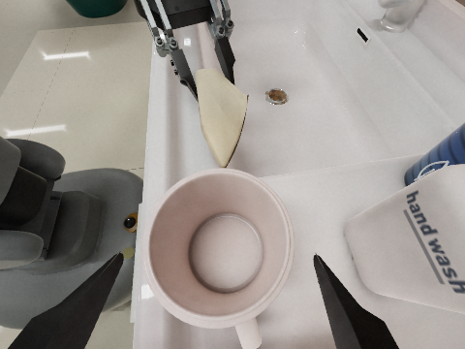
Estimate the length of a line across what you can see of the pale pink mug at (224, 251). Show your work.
Actual size ≈ 8.0 cm
Opposite edges: (148, 220), (287, 278)
Apparent size = sqrt((287 - 148)^2 + (278 - 220)^2) = 151 px
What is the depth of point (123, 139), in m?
1.205
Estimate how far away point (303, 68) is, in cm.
53.5
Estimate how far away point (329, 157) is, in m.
0.400
